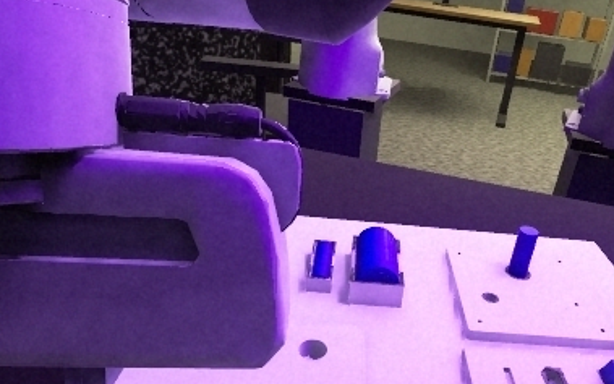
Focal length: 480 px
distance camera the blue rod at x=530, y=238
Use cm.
About 35.4 cm.
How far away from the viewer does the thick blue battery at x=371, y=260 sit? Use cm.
About 34.6 cm.
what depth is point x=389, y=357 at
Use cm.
About 30.2 cm.
